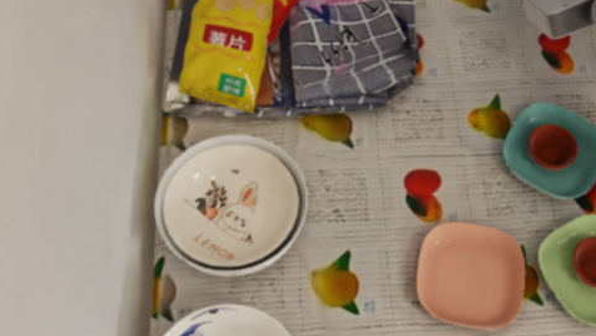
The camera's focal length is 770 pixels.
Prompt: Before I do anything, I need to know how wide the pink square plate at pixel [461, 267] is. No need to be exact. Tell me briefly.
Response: 15 cm wide.

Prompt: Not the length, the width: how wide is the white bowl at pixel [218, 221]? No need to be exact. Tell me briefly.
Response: Probably around 18 cm.

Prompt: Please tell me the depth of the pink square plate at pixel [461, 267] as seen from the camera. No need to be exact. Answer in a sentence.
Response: That's 106 cm.

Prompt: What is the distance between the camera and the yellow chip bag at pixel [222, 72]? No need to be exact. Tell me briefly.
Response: Depth: 110 cm.

